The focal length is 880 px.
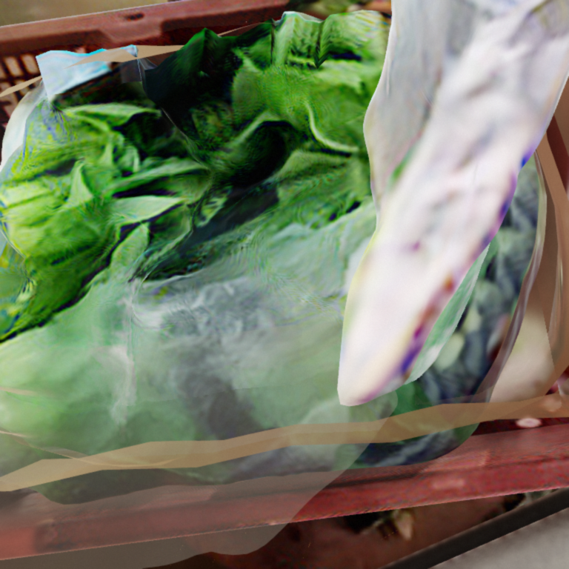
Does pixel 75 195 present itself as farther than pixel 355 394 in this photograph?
Yes

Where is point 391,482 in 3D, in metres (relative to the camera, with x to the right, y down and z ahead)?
(0.061, 0.113, 0.502)

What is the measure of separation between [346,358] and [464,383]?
14.9cm

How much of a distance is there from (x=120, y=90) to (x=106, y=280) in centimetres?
13.3

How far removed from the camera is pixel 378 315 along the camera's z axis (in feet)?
1.187

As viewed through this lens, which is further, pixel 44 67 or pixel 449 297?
pixel 44 67

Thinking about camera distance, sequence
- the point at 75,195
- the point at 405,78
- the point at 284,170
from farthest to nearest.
the point at 284,170 → the point at 75,195 → the point at 405,78

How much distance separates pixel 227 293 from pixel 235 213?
0.056 meters

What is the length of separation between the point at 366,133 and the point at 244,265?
0.131 m

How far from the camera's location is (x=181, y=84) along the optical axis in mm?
530

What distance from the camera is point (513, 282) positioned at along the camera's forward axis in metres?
0.503

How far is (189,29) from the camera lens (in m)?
0.596

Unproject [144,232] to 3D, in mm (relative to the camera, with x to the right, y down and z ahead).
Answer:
(-84, -31, 525)

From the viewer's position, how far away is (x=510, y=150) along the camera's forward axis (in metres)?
0.368

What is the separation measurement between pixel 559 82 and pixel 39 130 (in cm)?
32.2

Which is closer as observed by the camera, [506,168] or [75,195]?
[506,168]

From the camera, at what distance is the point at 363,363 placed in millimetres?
361

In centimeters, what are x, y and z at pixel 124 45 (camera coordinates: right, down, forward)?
(-11.0, -16.4, 60.3)

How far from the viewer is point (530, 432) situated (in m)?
0.598

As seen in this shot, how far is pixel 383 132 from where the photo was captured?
372mm

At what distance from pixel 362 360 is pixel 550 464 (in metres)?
0.196

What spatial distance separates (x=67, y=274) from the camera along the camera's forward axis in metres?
0.530

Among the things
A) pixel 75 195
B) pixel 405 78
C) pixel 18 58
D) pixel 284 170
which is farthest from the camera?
pixel 18 58
